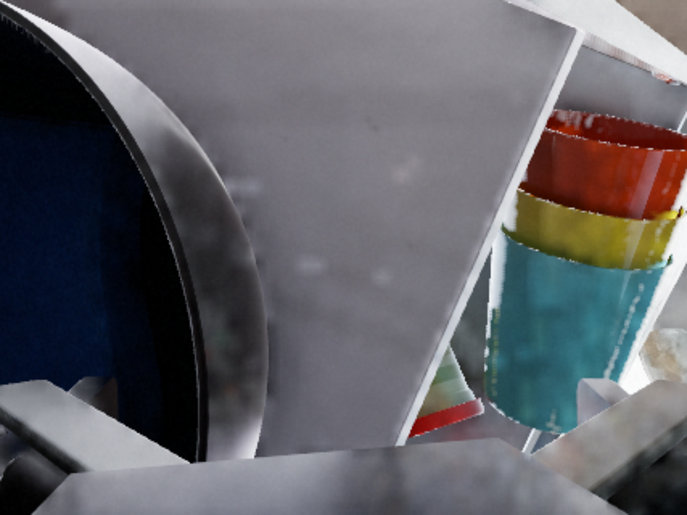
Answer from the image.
The range from the camera to the yellow cup at column 557, row 221 is 38.0 cm.
The range from the camera to the spot at pixel column 465, row 380 is 48.4 cm.
The range from the camera to the spot at pixel column 657, row 237 is 38.1 cm.
The range from the camera to the spot at pixel column 29, row 488 is 10.5 cm.
